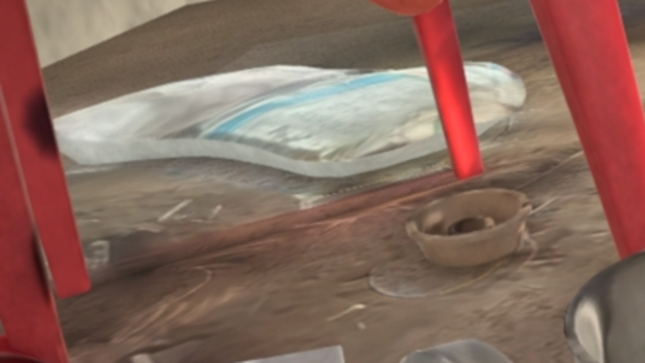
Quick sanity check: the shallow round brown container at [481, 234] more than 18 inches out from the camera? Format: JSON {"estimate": true}
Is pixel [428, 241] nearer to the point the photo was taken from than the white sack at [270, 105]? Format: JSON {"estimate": true}
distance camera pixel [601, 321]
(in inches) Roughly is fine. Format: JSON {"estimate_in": 27}
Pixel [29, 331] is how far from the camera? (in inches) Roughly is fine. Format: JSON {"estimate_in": 40}
